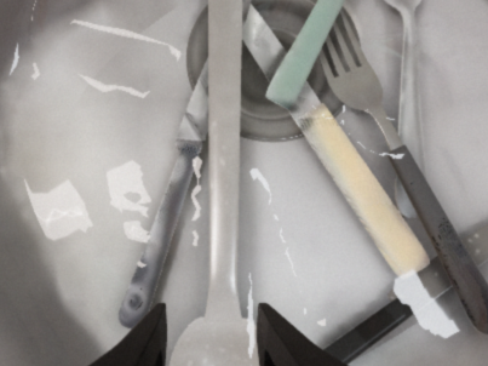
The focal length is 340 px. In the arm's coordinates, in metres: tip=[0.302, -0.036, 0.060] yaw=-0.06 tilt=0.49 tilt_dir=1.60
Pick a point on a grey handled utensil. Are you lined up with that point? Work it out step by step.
Grey handled utensil: at (127, 313)
Where the gripper would land: (213, 296)
Gap right in the image ≈ -0.043 m
Gap up in the image ≈ -0.012 m
Image right, in the arm's axes = (cos(yaw), sin(yaw)) = (cos(-0.06), sin(-0.06)) = (0.998, -0.060)
Image up, in the arm's axes = (-sin(yaw), cos(yaw)) = (0.060, 0.998)
Move = gap right × image right + gap up × image up = -0.043 × (0.998, -0.060) + (-0.012) × (0.060, 0.998) = (-0.044, -0.009) m
Target = tip + move = (0.302, -0.036) + (-0.044, -0.009) = (0.258, -0.045) m
Distance to move = √((-0.044)² + (-0.009)²) = 0.045 m
Lined up (within 0.02 m)? 0.045 ≥ 0.02, so no
